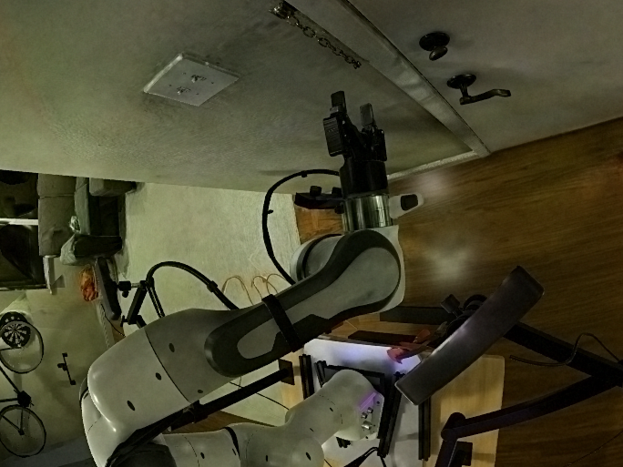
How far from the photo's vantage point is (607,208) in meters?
1.107

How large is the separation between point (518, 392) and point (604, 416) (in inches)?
19.45

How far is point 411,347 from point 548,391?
107.1 centimetres

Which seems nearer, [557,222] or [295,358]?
[295,358]

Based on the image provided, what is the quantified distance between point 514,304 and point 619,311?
1491mm

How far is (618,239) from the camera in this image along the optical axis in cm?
108.2

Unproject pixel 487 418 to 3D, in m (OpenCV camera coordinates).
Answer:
(0.220, 0.256, 0.378)

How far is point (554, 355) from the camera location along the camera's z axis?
12.04 inches

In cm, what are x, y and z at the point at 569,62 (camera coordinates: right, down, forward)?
(58.4, -38.3, 56.4)

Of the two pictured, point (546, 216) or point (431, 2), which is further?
point (546, 216)

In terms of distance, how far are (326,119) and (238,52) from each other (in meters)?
0.176

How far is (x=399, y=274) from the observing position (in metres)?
0.408

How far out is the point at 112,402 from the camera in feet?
1.040

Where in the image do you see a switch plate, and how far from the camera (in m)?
[165, 85], 0.518 m

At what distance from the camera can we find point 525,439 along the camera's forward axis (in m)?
1.351

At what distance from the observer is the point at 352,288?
0.381m

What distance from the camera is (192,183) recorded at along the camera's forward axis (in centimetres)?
119.4

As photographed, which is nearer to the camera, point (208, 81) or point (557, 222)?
point (208, 81)
